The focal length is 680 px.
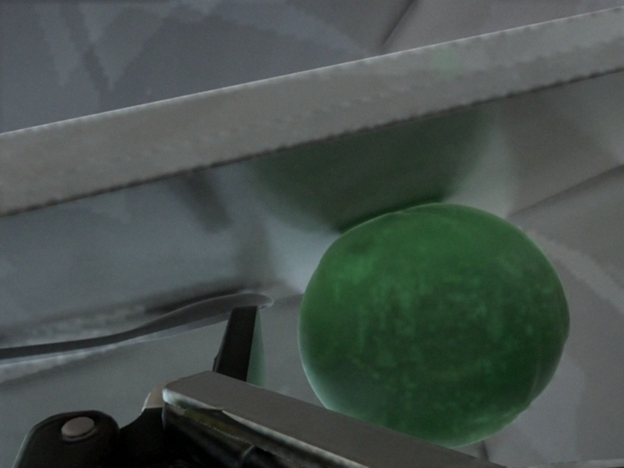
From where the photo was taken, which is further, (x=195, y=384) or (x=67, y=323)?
(x=67, y=323)

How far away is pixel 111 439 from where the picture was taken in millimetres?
104

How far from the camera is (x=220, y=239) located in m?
0.123

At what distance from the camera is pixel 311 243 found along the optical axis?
16.9 centimetres

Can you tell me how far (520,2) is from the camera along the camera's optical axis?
0.243m

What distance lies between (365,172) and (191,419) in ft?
0.155

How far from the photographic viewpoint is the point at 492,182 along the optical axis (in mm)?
161

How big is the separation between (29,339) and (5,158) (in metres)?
0.128

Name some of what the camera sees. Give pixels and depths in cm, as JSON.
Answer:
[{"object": "spoon", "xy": [211, 308], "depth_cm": 21.3}, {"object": "green ball", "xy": [496, 322], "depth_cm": 13.3}]

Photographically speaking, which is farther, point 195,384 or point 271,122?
point 195,384

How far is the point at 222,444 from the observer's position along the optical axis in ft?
0.326

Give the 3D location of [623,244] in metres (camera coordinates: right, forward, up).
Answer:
(0.104, 0.225, -0.004)

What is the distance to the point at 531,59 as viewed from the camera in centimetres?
8.8

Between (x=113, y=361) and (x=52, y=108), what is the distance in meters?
0.125

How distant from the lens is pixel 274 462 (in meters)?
0.089

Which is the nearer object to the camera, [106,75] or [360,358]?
[360,358]

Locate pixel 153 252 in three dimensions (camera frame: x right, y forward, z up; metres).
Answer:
(-0.027, 0.116, -0.003)

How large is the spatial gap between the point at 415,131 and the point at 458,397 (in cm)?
6.7
